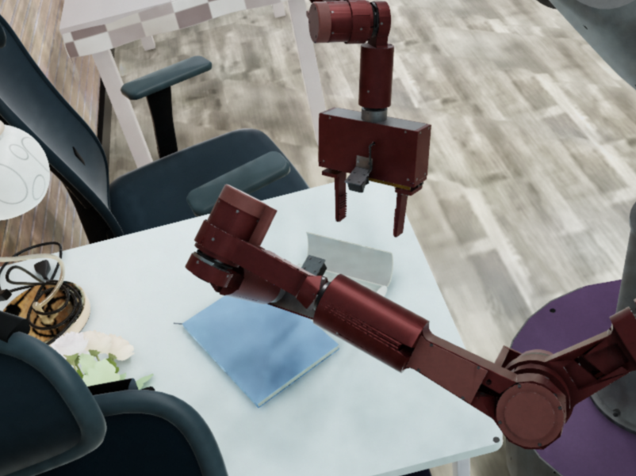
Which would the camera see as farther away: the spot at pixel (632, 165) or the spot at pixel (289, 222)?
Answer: The spot at pixel (632, 165).
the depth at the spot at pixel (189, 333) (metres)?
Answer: Roughly 1.17 metres.
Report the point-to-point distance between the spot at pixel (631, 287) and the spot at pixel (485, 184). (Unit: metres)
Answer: Roughly 1.25 metres.
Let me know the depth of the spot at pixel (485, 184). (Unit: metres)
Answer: Roughly 2.48 metres.
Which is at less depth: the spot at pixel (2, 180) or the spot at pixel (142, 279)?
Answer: The spot at pixel (2, 180).
